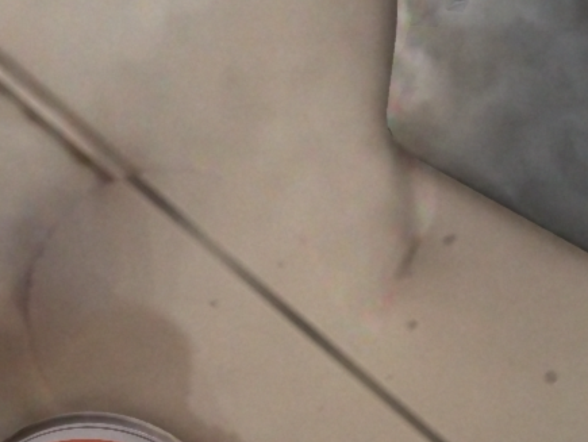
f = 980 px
Along the viewing direction, how far away is the surface at (303, 91)?
(A) 0.330 m
(B) 0.153 m
(C) 0.224 m
(D) 0.484 m

(C)

From this vantage point, how far off is the surface at (569, 291)?
(A) 1.128 m
(B) 0.406 m
(C) 0.243 m
(D) 0.676 m

(C)

Please tell me the depth of the surface at (346, 195) as seen from the camera.
(A) 0.231 m
(B) 0.117 m

(A)

is the camera less than 0.3 m away from the surface at (506, 342)
(A) Yes
(B) No

(A)

Distance of the surface at (120, 353) from the lens?
(A) 0.233 m
(B) 0.357 m
(C) 0.152 m

(A)

how far away is the surface at (153, 371) from the surface at (303, 91)
(A) 0.694 m
(B) 0.157 m
(C) 0.330 m
(D) 0.075 m

(D)

